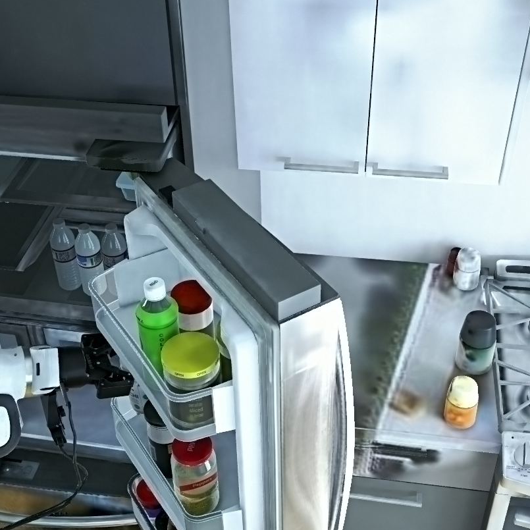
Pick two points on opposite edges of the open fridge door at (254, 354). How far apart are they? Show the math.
Actual size ~ 34.1 cm
Opposite edges: (133, 377), (346, 337)
Size in pixels = sqrt((346 - 133)**2 + (377 - 337)**2) = 217 px
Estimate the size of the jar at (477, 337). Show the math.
Actual size ~ 16.7 cm
Opposite edges: (471, 373), (482, 310)
Size in pixels = sqrt((482 - 471)**2 + (373 - 310)**2) = 64 px
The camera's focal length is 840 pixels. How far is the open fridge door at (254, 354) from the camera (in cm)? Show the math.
Depth = focal length * actual size / size in pixels = 840 * 34.1 / 217 = 132.0 cm
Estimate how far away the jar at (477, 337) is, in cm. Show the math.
Depth = focal length * actual size / size in pixels = 840 * 16.7 / 64 = 219.2 cm
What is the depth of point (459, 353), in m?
2.13
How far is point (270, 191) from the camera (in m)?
2.43
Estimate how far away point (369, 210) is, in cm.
241.5
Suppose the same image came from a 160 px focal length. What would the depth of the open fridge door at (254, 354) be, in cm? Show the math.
Depth = focal length * actual size / size in pixels = 160 * 34.1 / 217 = 25.1 cm
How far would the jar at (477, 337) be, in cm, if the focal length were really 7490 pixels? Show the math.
Depth = focal length * actual size / size in pixels = 7490 * 16.7 / 64 = 1954.4 cm
